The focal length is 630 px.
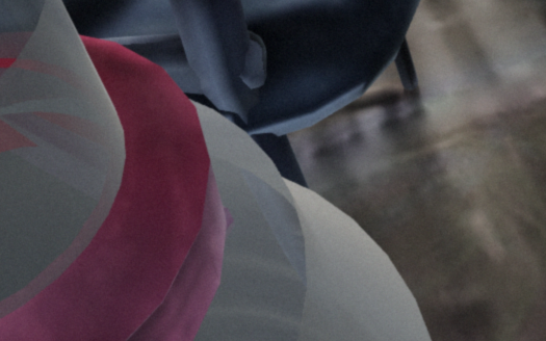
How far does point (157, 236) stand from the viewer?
0.093 meters

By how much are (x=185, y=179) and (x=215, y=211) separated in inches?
0.40

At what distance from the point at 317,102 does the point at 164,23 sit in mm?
60

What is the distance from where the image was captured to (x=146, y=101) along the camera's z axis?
10.9 cm

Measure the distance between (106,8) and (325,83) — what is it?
82mm

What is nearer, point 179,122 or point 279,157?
point 179,122

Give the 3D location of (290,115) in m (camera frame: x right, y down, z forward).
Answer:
(0.006, -0.019, 0.217)

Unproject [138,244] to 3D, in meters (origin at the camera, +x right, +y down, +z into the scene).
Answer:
(-0.019, 0.011, 0.092)

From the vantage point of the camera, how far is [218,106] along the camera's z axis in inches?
8.25

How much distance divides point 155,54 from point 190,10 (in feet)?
0.087

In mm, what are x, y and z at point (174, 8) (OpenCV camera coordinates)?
(-29, -48, 189)

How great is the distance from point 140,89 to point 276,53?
108mm

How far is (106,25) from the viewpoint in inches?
8.76

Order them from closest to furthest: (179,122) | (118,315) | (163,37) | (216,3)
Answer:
(118,315) → (179,122) → (216,3) → (163,37)

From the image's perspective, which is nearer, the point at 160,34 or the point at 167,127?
the point at 167,127

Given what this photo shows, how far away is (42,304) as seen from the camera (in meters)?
0.086

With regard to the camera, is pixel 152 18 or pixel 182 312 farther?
pixel 152 18

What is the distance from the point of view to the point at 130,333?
8.6 centimetres

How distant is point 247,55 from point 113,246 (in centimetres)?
12.1

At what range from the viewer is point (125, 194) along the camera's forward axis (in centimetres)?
9.6

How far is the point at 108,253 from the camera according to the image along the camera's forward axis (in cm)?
9.0

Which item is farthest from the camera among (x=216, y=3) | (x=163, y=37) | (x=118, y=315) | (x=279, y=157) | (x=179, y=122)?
(x=279, y=157)

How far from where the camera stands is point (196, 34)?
19.0 centimetres
